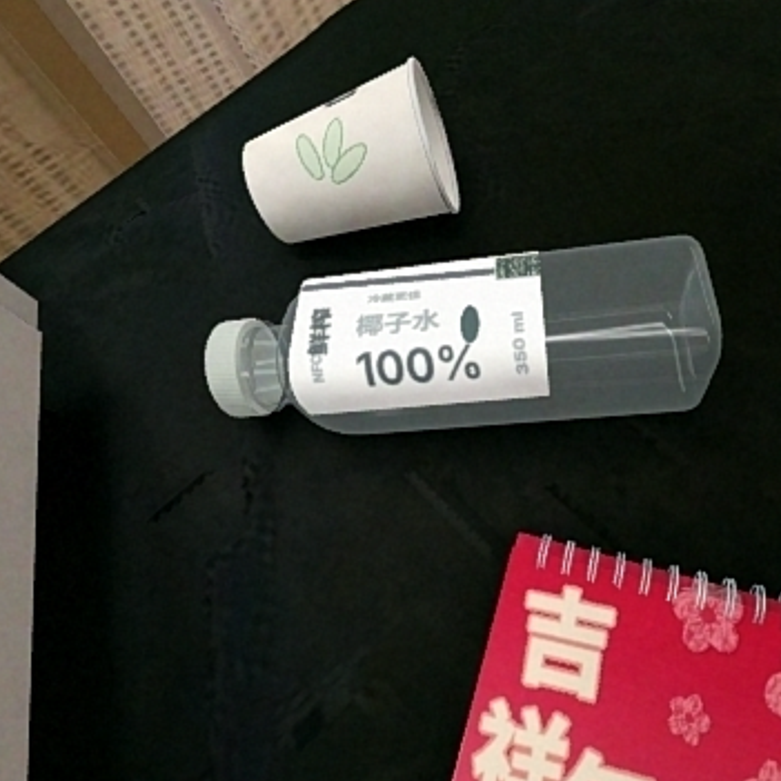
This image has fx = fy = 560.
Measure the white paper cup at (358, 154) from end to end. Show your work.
Real size ≈ 10.3 cm
Edges: (247, 182), (444, 133)
Apparent size = √((444 - 247)² + (182 - 133)²) = 203 px
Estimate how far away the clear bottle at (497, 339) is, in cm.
19.5
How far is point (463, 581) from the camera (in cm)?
20.1
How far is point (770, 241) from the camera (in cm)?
24.2
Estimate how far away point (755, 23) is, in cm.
30.7
